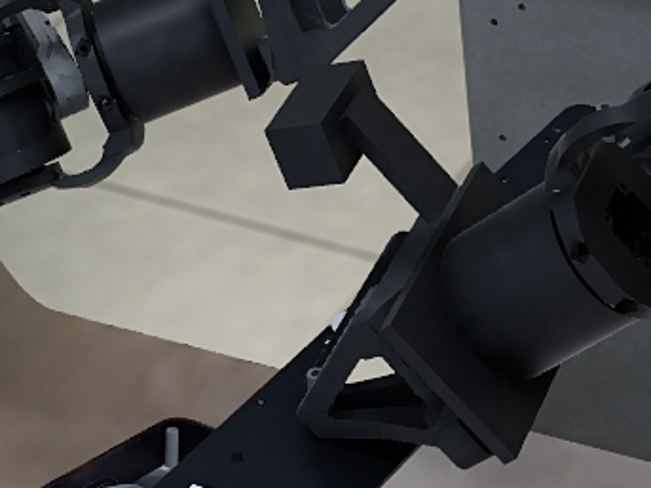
The surface at (x=171, y=369) from the surface at (x=465, y=357), distance? Round it.
Answer:
52 cm
Is the surface at (x=465, y=357) nearer to the point the photo was taken from than the surface at (x=101, y=369)? Yes or no?
Answer:
yes
Tell me which of the surface at (x=194, y=16) and the surface at (x=171, y=369) is more distant from the lens.
Answer:
the surface at (x=171, y=369)
Give me the depth of the surface at (x=42, y=122). Round it.
Answer:
107 cm
Which is nearer to the camera, would you say: the surface at (x=520, y=67) or the surface at (x=583, y=147)?
Answer:
the surface at (x=583, y=147)
